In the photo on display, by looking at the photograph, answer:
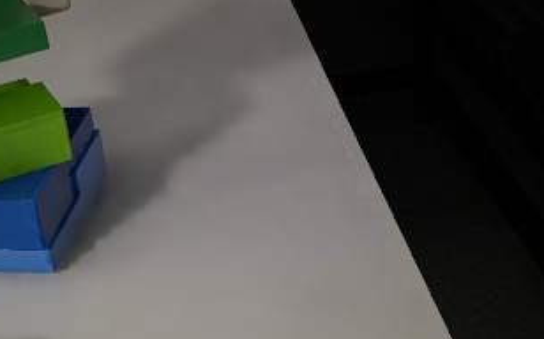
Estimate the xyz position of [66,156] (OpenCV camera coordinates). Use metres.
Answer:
(-0.073, -0.005, 0.334)

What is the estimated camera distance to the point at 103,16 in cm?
54.8

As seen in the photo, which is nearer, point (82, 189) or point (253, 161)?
point (82, 189)

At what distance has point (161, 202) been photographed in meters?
0.365

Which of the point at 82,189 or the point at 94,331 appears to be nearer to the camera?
the point at 94,331

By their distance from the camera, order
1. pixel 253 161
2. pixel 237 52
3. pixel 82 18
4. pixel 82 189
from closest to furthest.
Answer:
pixel 82 189
pixel 253 161
pixel 237 52
pixel 82 18

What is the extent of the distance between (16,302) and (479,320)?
157.9 cm

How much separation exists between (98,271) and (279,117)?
0.125 metres

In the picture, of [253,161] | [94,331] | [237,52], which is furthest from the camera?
[237,52]

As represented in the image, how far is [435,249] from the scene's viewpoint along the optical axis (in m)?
2.007

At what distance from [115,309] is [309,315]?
64 millimetres

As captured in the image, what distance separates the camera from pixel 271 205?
35.7 cm

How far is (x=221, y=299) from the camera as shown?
0.310 metres

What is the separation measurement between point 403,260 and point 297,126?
0.351ft

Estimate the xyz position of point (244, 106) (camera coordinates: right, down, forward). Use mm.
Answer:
(-12, -29, 431)

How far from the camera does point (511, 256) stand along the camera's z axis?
77.44 inches

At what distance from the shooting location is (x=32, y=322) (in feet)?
1.007

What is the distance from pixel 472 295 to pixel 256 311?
162.6 centimetres

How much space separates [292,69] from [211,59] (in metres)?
0.046

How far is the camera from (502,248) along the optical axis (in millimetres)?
1995

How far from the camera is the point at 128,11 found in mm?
552

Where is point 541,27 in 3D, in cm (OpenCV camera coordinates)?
(16.3, -8.6, 57.9)
